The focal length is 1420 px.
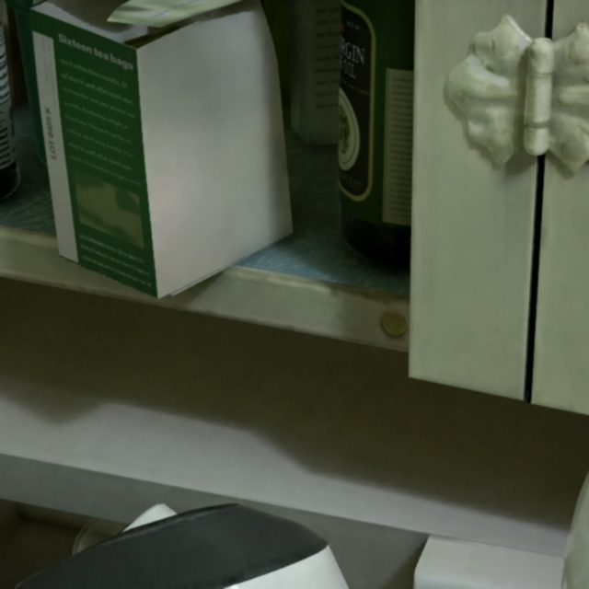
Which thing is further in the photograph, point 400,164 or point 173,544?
point 400,164

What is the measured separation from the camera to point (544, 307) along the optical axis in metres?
0.51

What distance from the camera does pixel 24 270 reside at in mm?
629

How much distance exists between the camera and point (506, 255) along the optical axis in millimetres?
507

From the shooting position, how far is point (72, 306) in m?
0.78

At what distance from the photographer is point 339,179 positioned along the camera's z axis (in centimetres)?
58.6

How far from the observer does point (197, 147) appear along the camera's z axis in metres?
0.55

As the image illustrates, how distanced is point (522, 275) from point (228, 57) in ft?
0.47

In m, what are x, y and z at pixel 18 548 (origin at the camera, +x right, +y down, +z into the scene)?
(-0.186, 0.171, 0.958)

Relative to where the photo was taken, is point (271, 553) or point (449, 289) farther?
point (449, 289)

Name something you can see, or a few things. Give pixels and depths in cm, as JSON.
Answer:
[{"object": "green white box", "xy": [119, 77], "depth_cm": 52.0}]

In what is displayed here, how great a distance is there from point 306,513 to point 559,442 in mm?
126

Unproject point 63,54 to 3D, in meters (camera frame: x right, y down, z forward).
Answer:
(-0.087, -0.091, 0.538)

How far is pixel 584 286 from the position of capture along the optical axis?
0.50 m

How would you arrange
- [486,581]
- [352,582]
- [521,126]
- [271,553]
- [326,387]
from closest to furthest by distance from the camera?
[271,553]
[521,126]
[486,581]
[352,582]
[326,387]

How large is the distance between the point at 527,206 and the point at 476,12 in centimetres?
7.0

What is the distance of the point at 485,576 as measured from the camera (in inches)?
22.01

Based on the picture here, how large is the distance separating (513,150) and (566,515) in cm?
18.2
